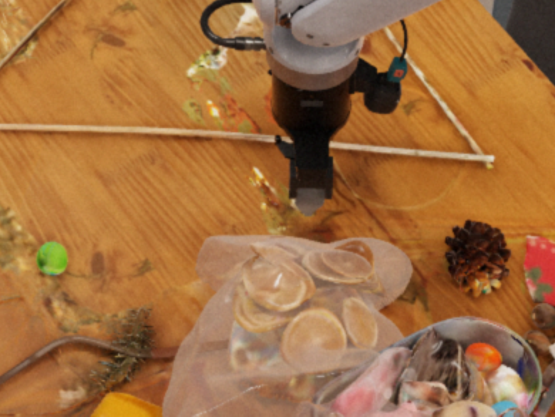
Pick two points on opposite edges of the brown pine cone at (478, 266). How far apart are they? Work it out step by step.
True size ≈ 6.4 cm
Opposite edges: (478, 222), (478, 296)
Size in the image = 296 − 222 = 74 px
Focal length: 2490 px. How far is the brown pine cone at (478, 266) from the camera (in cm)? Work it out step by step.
Distance = focal length × true size / size in the image = 2490 × 6.4 / 74 = 215.4 cm
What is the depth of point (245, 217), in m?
2.20
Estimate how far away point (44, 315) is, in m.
2.12
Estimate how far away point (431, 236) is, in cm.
220.9
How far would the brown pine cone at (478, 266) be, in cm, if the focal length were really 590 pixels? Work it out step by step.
Distance = focal length × true size / size in the image = 590 × 6.4 / 74 = 51.0 cm
